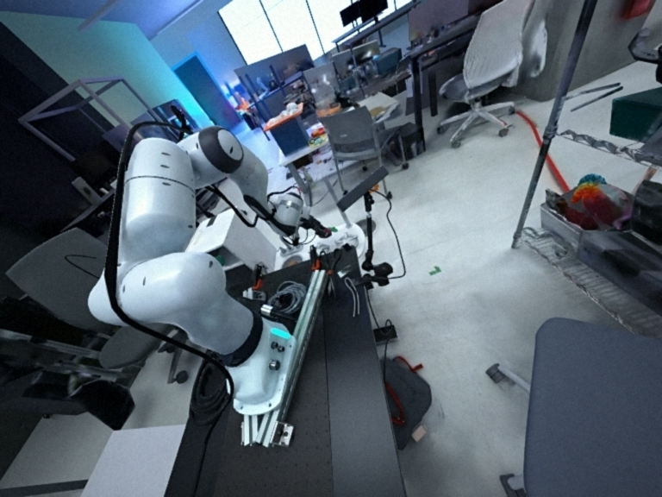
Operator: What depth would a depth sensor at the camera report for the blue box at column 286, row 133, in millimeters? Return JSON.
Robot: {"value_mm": 1953}
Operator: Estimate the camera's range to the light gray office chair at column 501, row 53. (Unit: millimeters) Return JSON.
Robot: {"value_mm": 1621}
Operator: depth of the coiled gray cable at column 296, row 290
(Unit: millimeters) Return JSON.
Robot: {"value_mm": 737}
